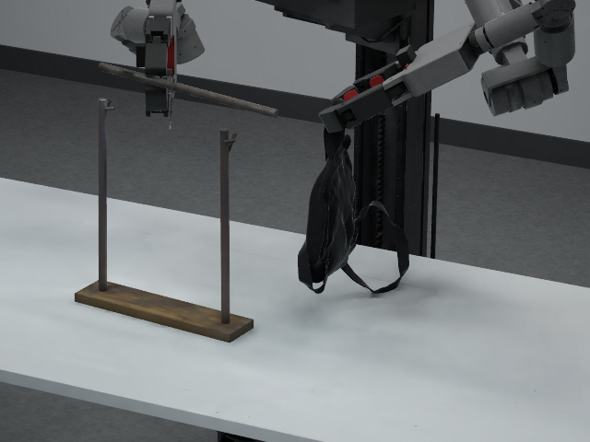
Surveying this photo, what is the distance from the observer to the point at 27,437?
5.713 meters

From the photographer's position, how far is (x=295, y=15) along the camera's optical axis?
16.210 feet

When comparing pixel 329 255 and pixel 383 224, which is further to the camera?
pixel 383 224

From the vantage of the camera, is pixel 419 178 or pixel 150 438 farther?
pixel 150 438

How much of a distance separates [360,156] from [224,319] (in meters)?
0.941

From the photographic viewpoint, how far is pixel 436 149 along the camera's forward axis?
521.1cm

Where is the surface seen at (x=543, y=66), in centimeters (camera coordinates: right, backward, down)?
(44.1, -440.1, -27.4)

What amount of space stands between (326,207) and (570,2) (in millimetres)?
552

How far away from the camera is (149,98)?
4.458 meters

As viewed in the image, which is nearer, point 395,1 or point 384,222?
point 395,1

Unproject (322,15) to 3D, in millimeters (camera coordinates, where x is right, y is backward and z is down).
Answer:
(53, -4867, -404)

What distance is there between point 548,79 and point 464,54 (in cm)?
28.3

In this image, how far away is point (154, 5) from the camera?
15.065 feet

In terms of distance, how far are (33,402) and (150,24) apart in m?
1.630

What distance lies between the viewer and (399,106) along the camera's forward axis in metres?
5.141

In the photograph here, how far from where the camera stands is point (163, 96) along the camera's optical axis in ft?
14.612

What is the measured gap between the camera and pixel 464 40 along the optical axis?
13.846 ft

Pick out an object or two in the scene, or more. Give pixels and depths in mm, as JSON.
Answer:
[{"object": "black backpack", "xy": [330, 235], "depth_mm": 4336}, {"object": "wooden stand", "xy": [112, 300], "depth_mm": 4518}, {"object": "brown bar", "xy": [176, 87], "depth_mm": 4413}]
